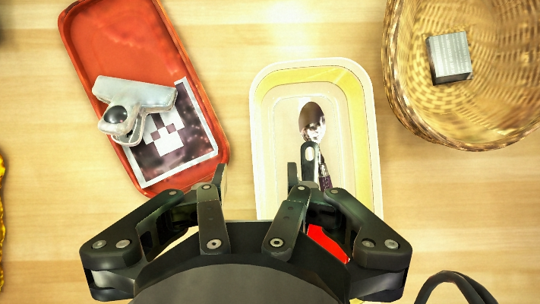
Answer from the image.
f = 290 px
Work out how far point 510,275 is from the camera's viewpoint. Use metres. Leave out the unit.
0.329

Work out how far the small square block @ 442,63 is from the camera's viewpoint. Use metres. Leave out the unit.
0.295

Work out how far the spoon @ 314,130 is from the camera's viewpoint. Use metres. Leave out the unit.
0.321

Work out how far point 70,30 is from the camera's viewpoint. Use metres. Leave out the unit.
0.325

